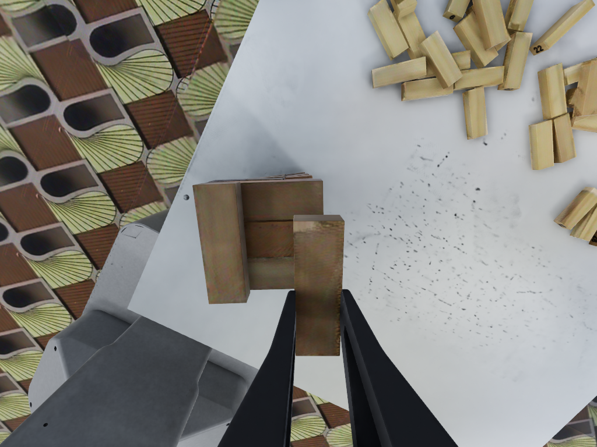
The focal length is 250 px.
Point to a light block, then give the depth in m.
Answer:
[406,23], 0.246 m

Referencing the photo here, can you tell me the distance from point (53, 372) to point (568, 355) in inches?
37.03

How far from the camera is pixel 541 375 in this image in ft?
1.19

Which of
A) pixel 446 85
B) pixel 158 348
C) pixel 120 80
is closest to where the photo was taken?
pixel 446 85

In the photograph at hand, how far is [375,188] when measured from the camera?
0.30 metres

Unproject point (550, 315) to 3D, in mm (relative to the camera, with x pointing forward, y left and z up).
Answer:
(339, -341, -125)

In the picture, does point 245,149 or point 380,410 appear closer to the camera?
point 380,410

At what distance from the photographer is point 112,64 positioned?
72.8cm

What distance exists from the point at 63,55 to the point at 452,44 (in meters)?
1.00

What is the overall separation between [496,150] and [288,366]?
1.094ft

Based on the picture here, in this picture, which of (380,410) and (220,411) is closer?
(380,410)

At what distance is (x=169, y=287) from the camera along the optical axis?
0.33 metres

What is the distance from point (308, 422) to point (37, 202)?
131.0 centimetres

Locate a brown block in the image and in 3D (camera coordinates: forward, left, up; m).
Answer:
[319,263], at (0.114, -0.009, -0.018)

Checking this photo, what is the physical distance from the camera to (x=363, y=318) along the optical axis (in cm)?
9.7

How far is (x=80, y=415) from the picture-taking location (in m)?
0.33

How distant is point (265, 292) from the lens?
0.33 m

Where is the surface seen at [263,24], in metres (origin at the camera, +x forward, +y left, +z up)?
(0.254, 0.035, 0.203)

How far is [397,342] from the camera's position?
349 millimetres
